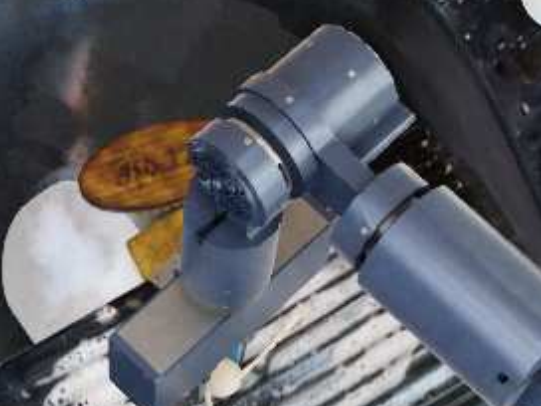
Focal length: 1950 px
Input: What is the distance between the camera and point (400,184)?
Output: Roughly 104.9 centimeters from the viewpoint.
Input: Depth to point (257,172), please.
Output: 105.1 centimeters, roughly.
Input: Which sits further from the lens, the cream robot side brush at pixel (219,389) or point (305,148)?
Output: Looks like the cream robot side brush at pixel (219,389).
